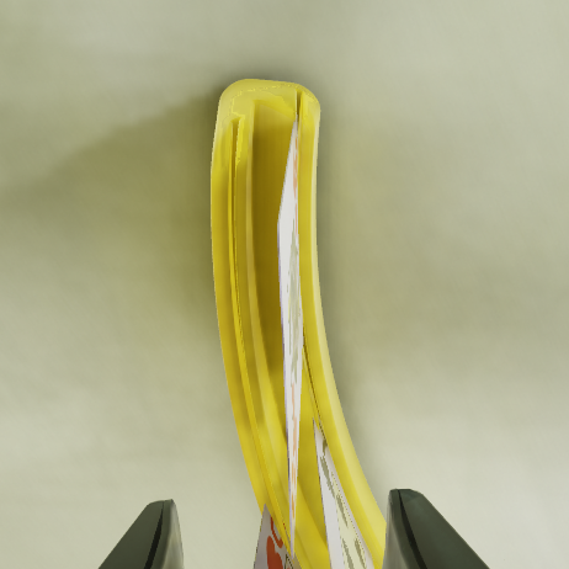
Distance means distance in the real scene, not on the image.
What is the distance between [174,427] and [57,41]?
0.114 m

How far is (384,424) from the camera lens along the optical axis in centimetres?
23.5

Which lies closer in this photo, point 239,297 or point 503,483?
point 239,297

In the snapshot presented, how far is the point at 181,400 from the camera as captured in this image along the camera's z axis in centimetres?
23.1

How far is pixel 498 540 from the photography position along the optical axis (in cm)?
25.3

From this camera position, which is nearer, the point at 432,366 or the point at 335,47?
the point at 335,47

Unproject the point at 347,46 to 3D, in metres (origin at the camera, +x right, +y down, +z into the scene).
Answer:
(0.016, -0.059, 0.193)

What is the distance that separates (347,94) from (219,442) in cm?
11.1

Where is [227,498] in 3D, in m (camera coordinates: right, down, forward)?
(-0.019, 0.069, 0.245)

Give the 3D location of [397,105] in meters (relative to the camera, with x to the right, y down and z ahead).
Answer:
(0.029, -0.046, 0.198)

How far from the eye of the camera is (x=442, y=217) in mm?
210

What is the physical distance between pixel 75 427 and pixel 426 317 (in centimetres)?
11.1

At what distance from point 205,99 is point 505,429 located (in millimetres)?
134

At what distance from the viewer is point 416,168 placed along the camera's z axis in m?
0.204

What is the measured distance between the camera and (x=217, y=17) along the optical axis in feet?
0.623

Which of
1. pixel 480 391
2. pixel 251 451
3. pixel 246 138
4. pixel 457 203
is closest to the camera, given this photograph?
pixel 246 138

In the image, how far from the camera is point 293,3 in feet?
0.619

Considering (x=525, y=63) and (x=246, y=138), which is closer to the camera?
(x=246, y=138)

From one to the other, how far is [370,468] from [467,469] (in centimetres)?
3.1

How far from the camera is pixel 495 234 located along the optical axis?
212 mm

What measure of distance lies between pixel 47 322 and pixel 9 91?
64 millimetres

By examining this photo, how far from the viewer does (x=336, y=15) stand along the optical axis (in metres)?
0.190

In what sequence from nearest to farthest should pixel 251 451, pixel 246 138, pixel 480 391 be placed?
pixel 246 138 → pixel 251 451 → pixel 480 391
